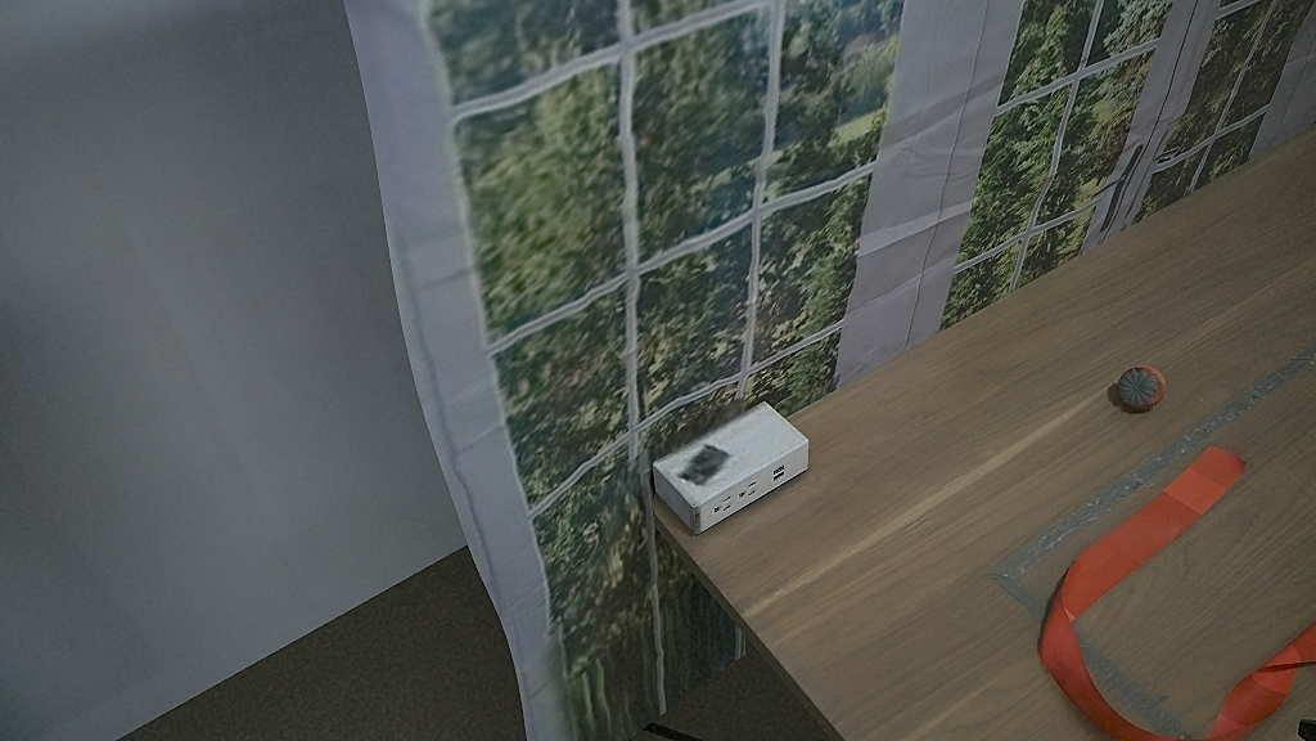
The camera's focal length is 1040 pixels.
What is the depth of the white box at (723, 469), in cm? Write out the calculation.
True size ≈ 14.8 cm
Edge pixels: (667, 504), (795, 427)
Size in pixels = √((795 − 667)² + (504 − 427)²) = 149 px
Depth = focal length × true size / size in pixels = 1040 × 14.8 / 149 = 103.3 cm
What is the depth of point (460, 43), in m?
0.602
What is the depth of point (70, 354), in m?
1.404
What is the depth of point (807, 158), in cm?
86.8
